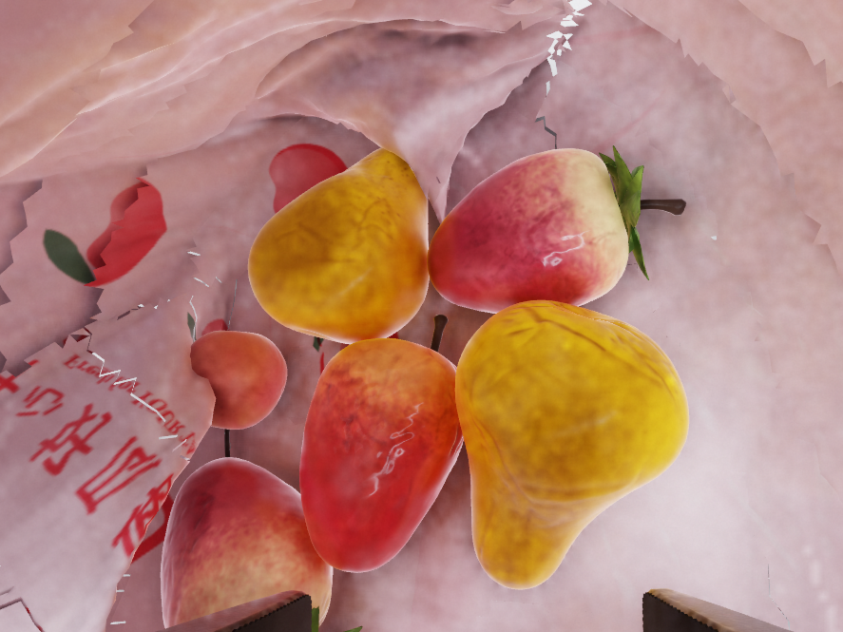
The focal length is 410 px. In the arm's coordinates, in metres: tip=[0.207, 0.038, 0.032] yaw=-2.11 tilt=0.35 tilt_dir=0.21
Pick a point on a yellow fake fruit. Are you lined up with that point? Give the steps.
Yellow fake fruit: pixel (532, 436)
Going straight down, the gripper lands at: (513, 568)
Error right in the image ≈ 0.011 m
Error up in the image ≈ 0.033 m
Image right, in the arm's axes = (cos(yaw), sin(yaw)) = (cos(-2.11), sin(-2.11)) = (-0.513, -0.858)
Image up, in the arm's axes = (-sin(yaw), cos(yaw)) = (0.858, -0.513)
Move = error right × image right + error up × image up = 0.011 × (-0.513, -0.858) + 0.033 × (0.858, -0.513) = (0.023, -0.026) m
Goal = tip + move = (0.207, 0.038) + (0.023, -0.026) = (0.230, 0.012) m
Distance to move = √(0.023² + (-0.026)²) = 0.035 m
Lined up (within 0.02 m)? 0.035 ≥ 0.02, so no
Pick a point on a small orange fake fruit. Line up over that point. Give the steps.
Small orange fake fruit: pixel (245, 356)
Going straight down, the gripper lands at: (513, 568)
Error right in the image ≈ -0.100 m
Error up in the image ≈ 0.064 m
Image right, in the arm's axes = (cos(yaw), sin(yaw)) = (cos(-2.11), sin(-2.11)) = (-0.513, -0.858)
Image up, in the arm's axes = (-sin(yaw), cos(yaw)) = (0.858, -0.513)
Move = error right × image right + error up × image up = -0.100 × (-0.513, -0.858) + 0.064 × (0.858, -0.513) = (0.106, 0.053) m
Goal = tip + move = (0.207, 0.038) + (0.106, 0.053) = (0.313, 0.091) m
Distance to move = √(0.106² + 0.053²) = 0.119 m
Lined up to begin with (within 0.02 m)? 0.119 ≥ 0.02, so no
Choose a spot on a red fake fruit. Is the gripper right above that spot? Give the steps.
Red fake fruit: pixel (404, 390)
Going straight down, the gripper lands at: (513, 568)
Error right in the image ≈ -0.030 m
Error up in the image ≈ 0.048 m
Image right, in the arm's axes = (cos(yaw), sin(yaw)) = (cos(-2.11), sin(-2.11)) = (-0.513, -0.858)
Image up, in the arm's axes = (-sin(yaw), cos(yaw)) = (0.858, -0.513)
Move = error right × image right + error up × image up = -0.030 × (-0.513, -0.858) + 0.048 × (0.858, -0.513) = (0.057, 0.001) m
Goal = tip + move = (0.207, 0.038) + (0.057, 0.001) = (0.264, 0.039) m
Distance to move = √(0.057² + 0.001²) = 0.057 m
Lined up (within 0.02 m)? 0.057 ≥ 0.02, so no
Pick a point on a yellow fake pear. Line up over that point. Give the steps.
Yellow fake pear: pixel (345, 245)
Going straight down, the gripper lands at: (513, 568)
Error right in the image ≈ -0.049 m
Error up in the image ≈ 0.094 m
Image right, in the arm's axes = (cos(yaw), sin(yaw)) = (cos(-2.11), sin(-2.11)) = (-0.513, -0.858)
Image up, in the arm's axes = (-sin(yaw), cos(yaw)) = (0.858, -0.513)
Move = error right × image right + error up × image up = -0.049 × (-0.513, -0.858) + 0.094 × (0.858, -0.513) = (0.106, -0.006) m
Goal = tip + move = (0.207, 0.038) + (0.106, -0.006) = (0.313, 0.032) m
Distance to move = √(0.106² + (-0.006)²) = 0.106 m
Lined up to begin with (within 0.02 m)? 0.106 ≥ 0.02, so no
